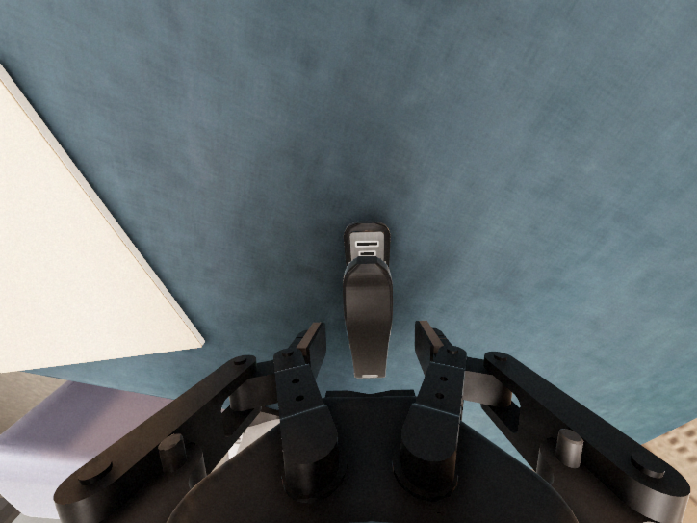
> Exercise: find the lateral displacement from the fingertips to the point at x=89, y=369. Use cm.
That's 28.3 centimeters left.
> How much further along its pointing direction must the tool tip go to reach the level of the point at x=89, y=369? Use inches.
Something like 2.9 inches.
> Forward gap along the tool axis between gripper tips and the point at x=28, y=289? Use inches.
1.3 inches from the fingertips.
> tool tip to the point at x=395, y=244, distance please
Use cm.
Roughly 6.8 centimeters.
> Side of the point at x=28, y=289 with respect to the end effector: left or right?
Should be left.
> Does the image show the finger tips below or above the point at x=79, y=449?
In the image, the finger tips are above the point at x=79, y=449.
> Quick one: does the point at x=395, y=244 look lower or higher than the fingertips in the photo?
In the photo, the point at x=395, y=244 appears higher than the fingertips.
